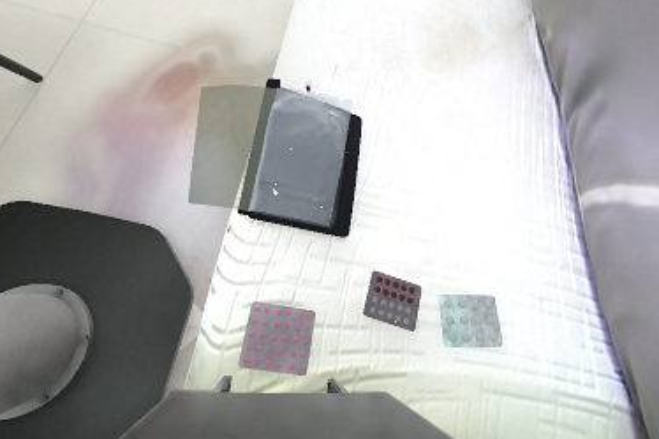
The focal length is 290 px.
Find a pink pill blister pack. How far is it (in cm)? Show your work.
Position in the image: (277, 334)
Opposite edges: (245, 333), (311, 343)
Size in the image = sqrt((311 - 245)**2 + (343 - 333)**2) = 67 px
True size ~ 6.9 cm
Depth = focal length * true size / size in the image = 290 * 6.9 / 67 = 29.9 cm
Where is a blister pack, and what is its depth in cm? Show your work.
Position in the image: (469, 311)
Opposite edges: (440, 320), (498, 320)
Size in the image = 498 - 440 = 58 px
True size ~ 7.2 cm
Depth = focal length * true size / size in the image = 290 * 7.2 / 58 = 36.0 cm
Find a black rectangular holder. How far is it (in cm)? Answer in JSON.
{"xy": [295, 136], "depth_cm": 31.5}
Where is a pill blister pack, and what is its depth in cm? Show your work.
Position in the image: (406, 295)
Opposite edges: (368, 292), (419, 309)
Size in the image = sqrt((419 - 368)**2 + (309 - 292)**2) = 54 px
True size ~ 6.4 cm
Depth = focal length * true size / size in the image = 290 * 6.4 / 54 = 34.4 cm
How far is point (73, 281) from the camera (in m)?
0.561
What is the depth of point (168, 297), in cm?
58.2
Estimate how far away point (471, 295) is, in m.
0.351
